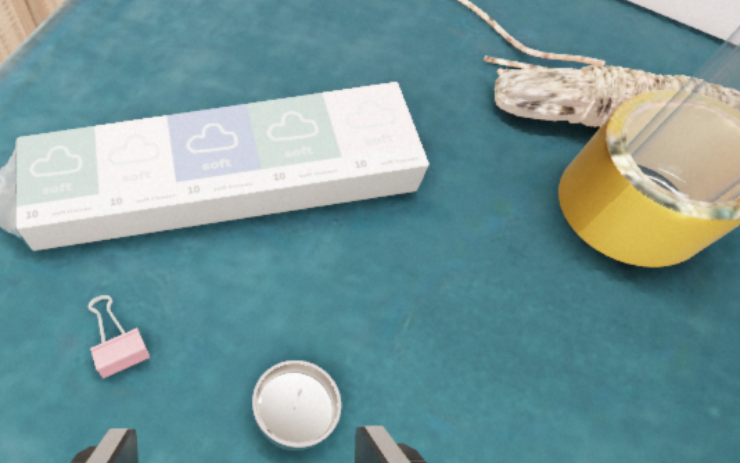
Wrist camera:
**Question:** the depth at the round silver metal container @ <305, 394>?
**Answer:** Approximately 302 mm.

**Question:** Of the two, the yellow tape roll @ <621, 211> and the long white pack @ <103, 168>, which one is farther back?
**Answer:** The yellow tape roll is the more distant one.

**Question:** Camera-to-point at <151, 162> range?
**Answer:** Depth: 343 mm.

